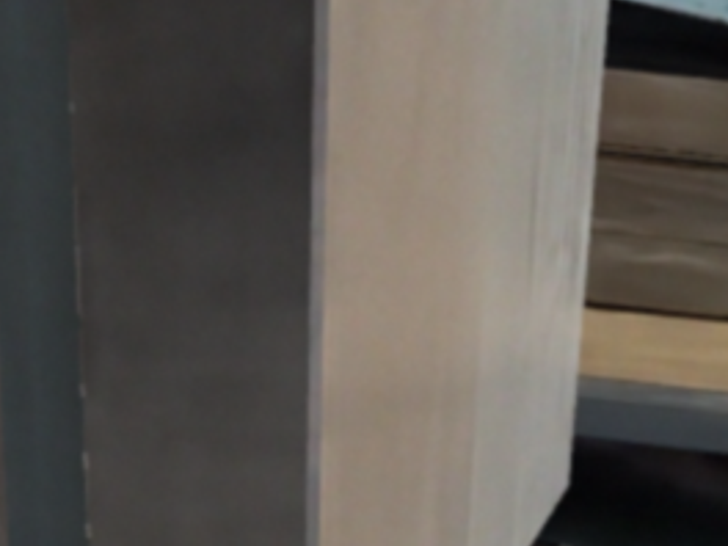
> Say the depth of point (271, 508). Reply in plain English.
Point (271, 508) sits 5.6 inches from the camera.
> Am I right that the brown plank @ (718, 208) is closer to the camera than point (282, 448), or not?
No
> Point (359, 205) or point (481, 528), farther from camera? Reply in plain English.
Ranking point (359, 205) and point (481, 528) by depth, the farther comes out as point (481, 528).
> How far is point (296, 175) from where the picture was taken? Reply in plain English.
Along the camera's viewing axis, point (296, 175) is 5.2 inches out.
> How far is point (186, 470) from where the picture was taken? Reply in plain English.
Seen from the camera, point (186, 470) lies at a depth of 5.8 inches.
